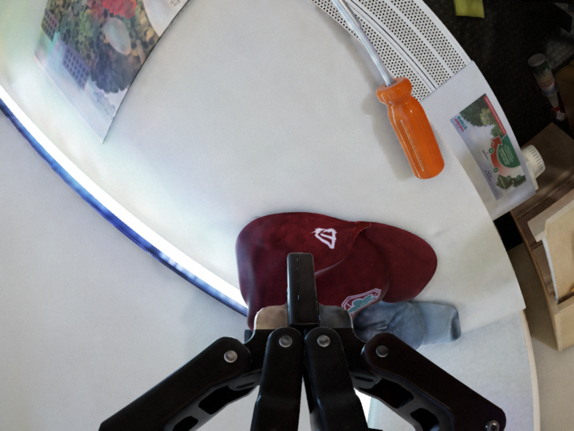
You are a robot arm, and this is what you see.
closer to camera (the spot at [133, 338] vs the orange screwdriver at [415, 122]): orange screwdriver at [415, 122]
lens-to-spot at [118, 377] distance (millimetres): 250
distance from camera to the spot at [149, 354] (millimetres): 298
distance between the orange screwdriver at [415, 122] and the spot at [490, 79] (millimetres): 953
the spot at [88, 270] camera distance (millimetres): 294
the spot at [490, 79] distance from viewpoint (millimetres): 653
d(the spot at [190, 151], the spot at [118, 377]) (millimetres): 324
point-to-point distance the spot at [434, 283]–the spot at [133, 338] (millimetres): 445
